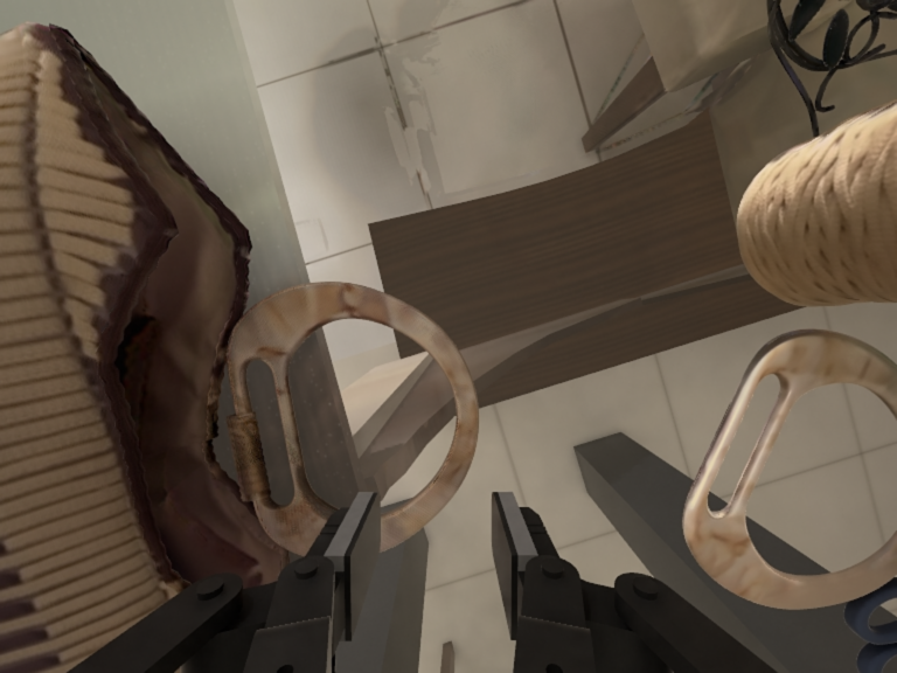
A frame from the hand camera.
How far does the TCP still need to travel forward to reach the level of the marbled ring handle at [773, 588]? Answer in millimetres. Leave out the unit.
92

What would it take, sideways and vertically, for the arm to point at the surface at [42, 636]? Answer in millimetres.
left: 142 and down: 45

Where's the surface at [291, 402] relative to you, gripper frame, all three ways? Answer in millimetres.
left: 86, up: 20 and forward: 93

The marbled ring handle at [773, 588]: left or right of the hand?
right

Is the surface at [854, 199] inside 270 millimeters of the manipulator's finger tips?
Yes.

